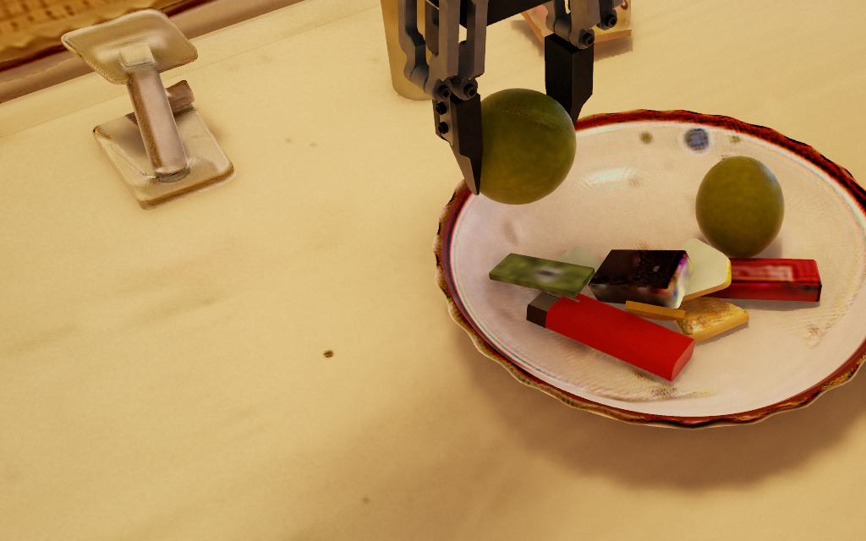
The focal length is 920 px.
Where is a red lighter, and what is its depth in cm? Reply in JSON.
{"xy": [671, 347], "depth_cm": 42.9}
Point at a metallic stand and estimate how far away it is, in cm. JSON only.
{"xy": [154, 133], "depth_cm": 59.1}
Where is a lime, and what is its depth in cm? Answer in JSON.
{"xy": [534, 143], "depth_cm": 40.3}
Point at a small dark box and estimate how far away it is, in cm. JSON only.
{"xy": [666, 280], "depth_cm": 44.1}
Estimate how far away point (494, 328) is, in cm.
45.1
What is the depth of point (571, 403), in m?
0.392
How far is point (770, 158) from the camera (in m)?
0.519
